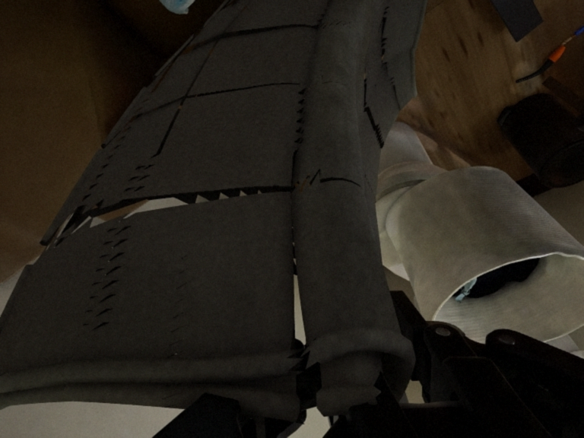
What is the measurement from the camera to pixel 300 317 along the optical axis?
1.177m

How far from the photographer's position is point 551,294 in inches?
35.81

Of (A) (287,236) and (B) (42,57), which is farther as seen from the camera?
(B) (42,57)

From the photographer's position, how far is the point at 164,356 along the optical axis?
10.3cm

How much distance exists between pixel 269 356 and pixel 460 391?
4.9cm

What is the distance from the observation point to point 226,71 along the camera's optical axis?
0.651ft

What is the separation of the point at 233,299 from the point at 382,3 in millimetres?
298

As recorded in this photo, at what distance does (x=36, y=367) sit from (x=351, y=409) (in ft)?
0.326

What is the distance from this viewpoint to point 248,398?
9.0cm

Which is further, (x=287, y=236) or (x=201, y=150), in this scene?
(x=201, y=150)

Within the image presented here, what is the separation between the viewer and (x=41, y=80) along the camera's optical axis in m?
0.487

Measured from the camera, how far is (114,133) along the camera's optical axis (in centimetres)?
22.9

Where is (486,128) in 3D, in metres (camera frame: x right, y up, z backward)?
(0.751, 0.351, -1.377)

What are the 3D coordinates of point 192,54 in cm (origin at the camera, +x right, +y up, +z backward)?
(-6.6, 10.9, -23.6)

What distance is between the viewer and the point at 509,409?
79mm

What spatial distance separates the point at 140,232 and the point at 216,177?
3.5cm

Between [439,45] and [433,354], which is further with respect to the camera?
[439,45]
